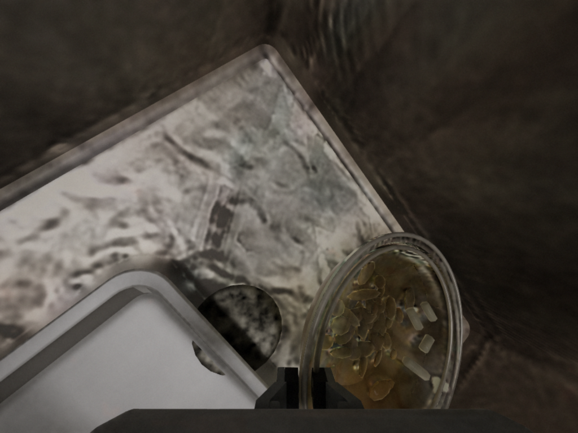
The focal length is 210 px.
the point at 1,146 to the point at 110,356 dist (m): 0.18
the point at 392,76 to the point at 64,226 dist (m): 0.29
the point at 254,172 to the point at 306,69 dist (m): 0.12
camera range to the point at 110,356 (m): 0.18
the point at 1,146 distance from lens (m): 0.14
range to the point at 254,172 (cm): 23
